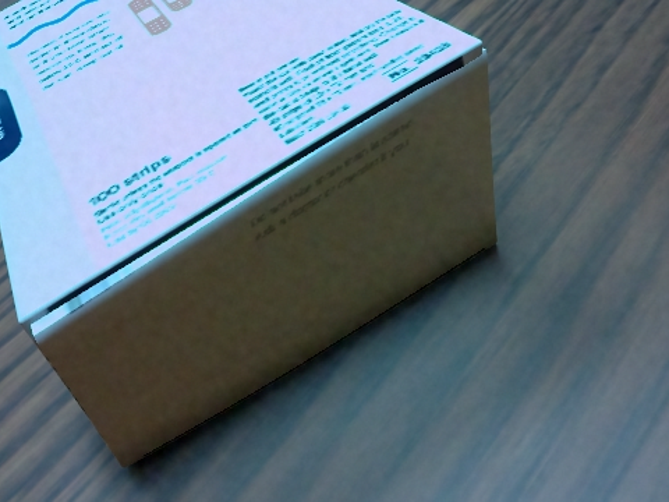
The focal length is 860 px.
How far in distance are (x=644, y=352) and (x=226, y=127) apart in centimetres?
7.4

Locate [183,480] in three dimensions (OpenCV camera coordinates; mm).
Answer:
(-25, 38, 141)

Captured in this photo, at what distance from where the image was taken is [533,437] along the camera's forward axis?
0.13 m

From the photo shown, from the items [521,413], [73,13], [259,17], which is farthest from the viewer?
[73,13]

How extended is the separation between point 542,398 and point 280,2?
86 millimetres

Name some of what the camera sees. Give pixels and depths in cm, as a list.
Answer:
- white medicine box (365,133): 12.8 cm

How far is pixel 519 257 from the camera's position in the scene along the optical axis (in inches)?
6.03

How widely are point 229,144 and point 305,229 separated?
0.02 m

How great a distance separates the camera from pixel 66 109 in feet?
0.51

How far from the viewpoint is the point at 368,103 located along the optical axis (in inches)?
5.02

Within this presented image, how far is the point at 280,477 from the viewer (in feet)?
0.44

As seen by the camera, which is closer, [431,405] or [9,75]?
[431,405]

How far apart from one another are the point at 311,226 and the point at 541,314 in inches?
1.65

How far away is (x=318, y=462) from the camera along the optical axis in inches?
5.32

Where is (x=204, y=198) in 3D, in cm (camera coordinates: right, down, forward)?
(-1.9, -0.8, 12.4)

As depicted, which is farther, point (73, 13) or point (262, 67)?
point (73, 13)

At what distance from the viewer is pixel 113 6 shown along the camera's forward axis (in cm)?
18.0

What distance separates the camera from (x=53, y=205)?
0.445ft
